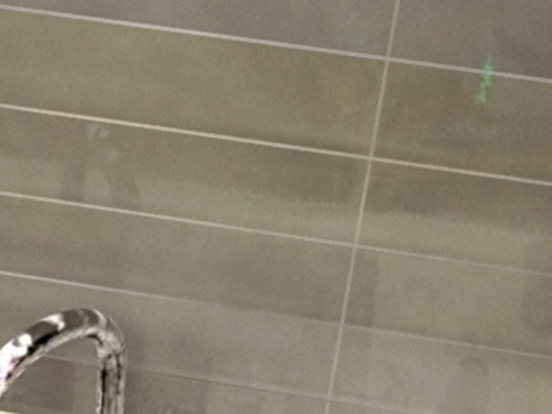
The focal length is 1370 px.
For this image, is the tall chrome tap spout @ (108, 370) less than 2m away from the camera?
yep
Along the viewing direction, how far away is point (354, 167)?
roughly 1.25m
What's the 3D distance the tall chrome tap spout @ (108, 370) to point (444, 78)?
roughly 0.44m
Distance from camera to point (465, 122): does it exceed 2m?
nope
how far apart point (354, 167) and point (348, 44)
roughly 0.13m
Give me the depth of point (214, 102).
roughly 1.23m
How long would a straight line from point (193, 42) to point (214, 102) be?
roughly 0.06m
